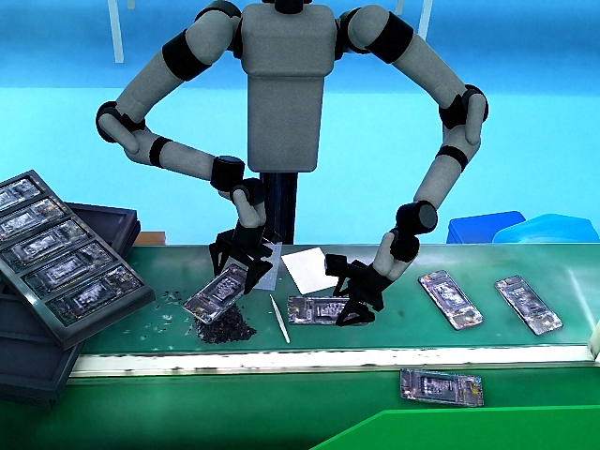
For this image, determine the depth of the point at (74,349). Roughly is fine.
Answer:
1.4 m
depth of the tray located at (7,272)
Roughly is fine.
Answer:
1.5 m
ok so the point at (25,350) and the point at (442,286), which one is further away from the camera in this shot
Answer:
the point at (442,286)
